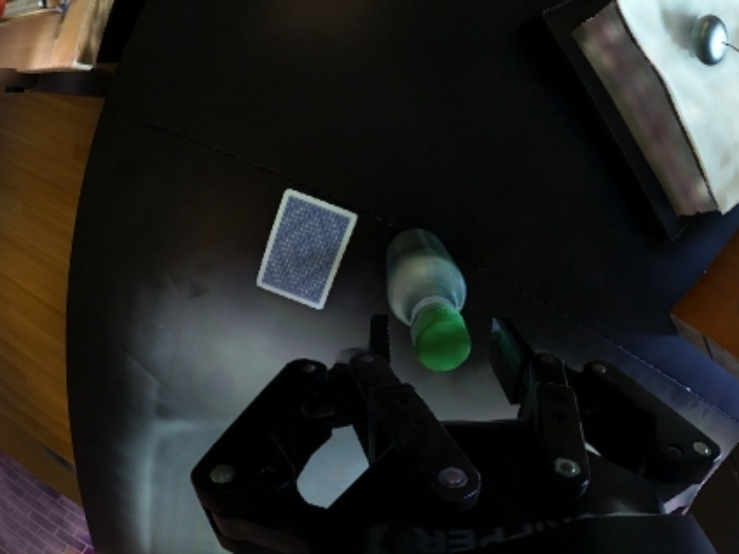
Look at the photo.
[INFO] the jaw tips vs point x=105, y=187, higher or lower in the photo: Lower
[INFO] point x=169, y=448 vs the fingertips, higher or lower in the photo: Lower
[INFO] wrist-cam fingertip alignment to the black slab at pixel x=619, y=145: Right by 160 millimeters, then up by 99 millimeters
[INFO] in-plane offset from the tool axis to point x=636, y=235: Right by 214 millimeters, then up by 21 millimeters
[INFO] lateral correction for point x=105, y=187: Left by 287 millimeters
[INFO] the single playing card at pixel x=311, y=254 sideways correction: Left by 84 millimeters
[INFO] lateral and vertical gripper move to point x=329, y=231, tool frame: Left by 68 millimeters, then up by 17 millimeters
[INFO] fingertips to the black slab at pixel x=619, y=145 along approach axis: 121 millimeters
